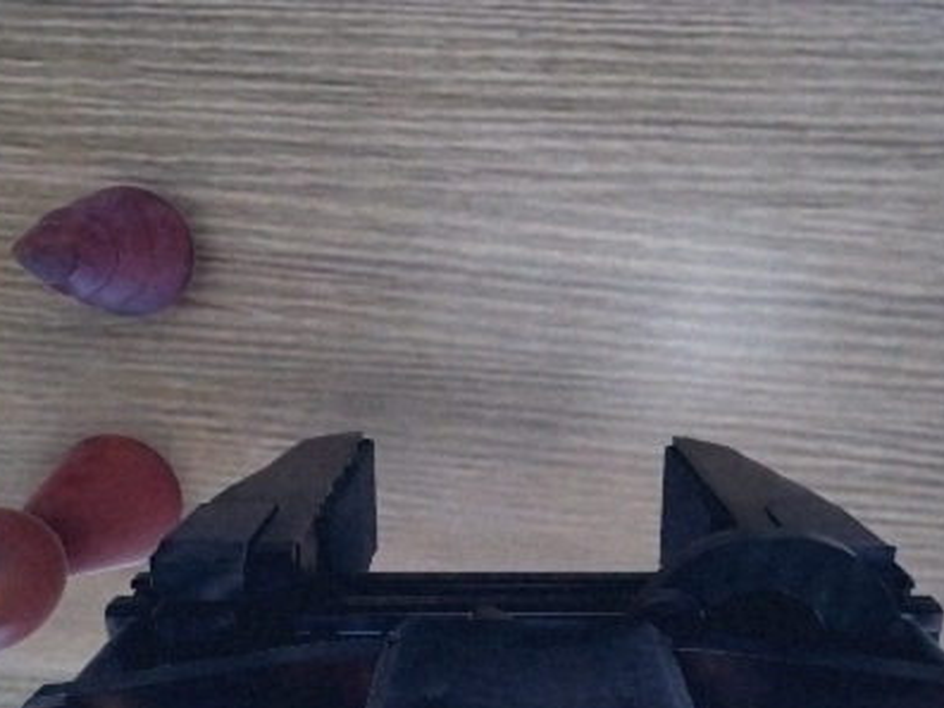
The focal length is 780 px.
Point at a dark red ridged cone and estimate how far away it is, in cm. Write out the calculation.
Pixel: (110, 237)
Edges: (41, 217), (192, 277)
Size in pixels = sqrt((192 - 41)**2 + (277 - 217)**2) = 162 px
Actual size ~ 3.8 cm
Depth = focal length * actual size / size in pixels = 780 * 3.8 / 162 = 18.3 cm
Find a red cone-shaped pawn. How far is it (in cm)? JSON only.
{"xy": [120, 516], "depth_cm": 20.3}
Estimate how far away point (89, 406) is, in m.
0.223
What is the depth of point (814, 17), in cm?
20.0
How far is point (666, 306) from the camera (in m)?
0.213
